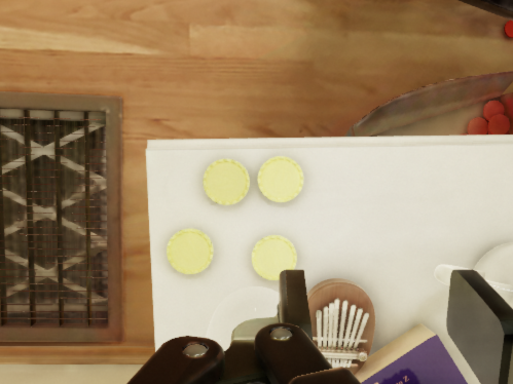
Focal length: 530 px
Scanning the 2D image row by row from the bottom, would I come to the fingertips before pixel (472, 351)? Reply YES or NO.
NO
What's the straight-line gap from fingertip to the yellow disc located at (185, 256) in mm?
227 millimeters
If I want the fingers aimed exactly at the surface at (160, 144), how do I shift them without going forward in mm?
109 millimeters to the left / 14 millimeters up
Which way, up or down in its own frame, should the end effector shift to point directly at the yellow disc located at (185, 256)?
down
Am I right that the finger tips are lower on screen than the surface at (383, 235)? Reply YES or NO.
YES
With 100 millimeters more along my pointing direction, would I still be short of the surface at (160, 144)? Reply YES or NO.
YES
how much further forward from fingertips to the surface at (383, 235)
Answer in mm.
209 millimeters
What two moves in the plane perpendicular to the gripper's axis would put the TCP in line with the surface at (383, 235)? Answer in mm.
49 millimeters to the right / 51 millimeters down
